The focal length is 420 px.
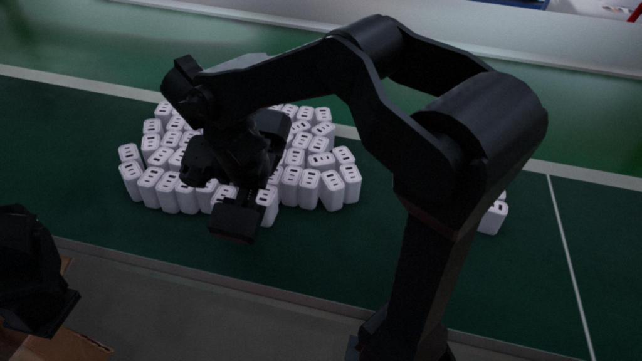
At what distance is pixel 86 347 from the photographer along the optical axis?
965 mm

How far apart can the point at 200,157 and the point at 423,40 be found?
35.3cm

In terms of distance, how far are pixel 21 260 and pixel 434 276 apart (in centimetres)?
43.6

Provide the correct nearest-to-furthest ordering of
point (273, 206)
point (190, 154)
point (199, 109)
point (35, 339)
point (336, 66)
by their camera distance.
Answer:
1. point (336, 66)
2. point (199, 109)
3. point (190, 154)
4. point (273, 206)
5. point (35, 339)

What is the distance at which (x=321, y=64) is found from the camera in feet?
0.85

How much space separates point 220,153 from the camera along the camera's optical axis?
0.45 meters

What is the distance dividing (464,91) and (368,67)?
5.2cm

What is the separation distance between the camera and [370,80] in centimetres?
22.2

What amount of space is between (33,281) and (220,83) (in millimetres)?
331

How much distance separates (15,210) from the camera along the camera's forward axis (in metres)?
0.46

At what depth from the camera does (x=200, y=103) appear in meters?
0.38

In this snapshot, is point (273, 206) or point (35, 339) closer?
point (273, 206)

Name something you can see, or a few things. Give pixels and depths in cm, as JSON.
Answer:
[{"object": "white adapter", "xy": [294, 158], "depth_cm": 69.7}]

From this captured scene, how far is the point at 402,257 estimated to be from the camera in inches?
11.85

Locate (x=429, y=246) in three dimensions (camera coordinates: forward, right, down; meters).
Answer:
(0.273, 0.071, 0.043)

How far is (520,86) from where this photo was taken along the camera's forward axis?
8.73 inches

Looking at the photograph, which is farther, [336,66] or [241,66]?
[241,66]

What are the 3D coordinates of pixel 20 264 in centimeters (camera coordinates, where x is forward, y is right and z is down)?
(45.7, -32.9, 9.2)
